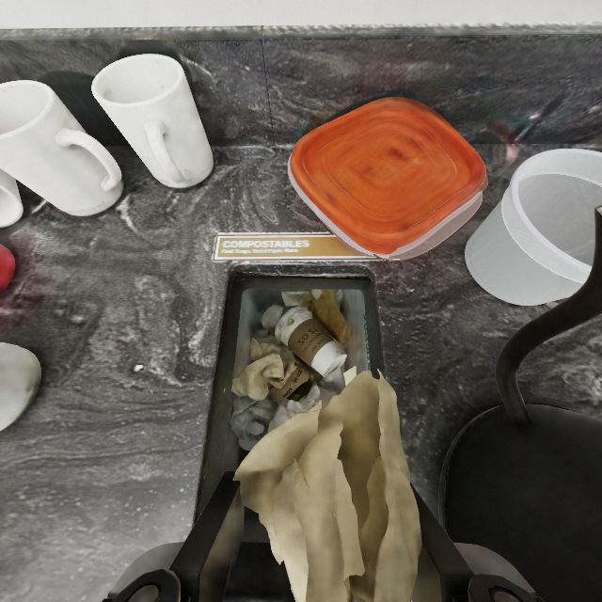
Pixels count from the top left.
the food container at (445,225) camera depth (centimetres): 19.9
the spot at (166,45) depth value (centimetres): 21.6
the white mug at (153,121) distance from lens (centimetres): 20.4
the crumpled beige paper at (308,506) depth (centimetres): 6.0
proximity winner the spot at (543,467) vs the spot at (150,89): spot at (543,467)
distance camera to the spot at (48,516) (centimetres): 16.5
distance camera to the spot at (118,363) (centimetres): 20.3
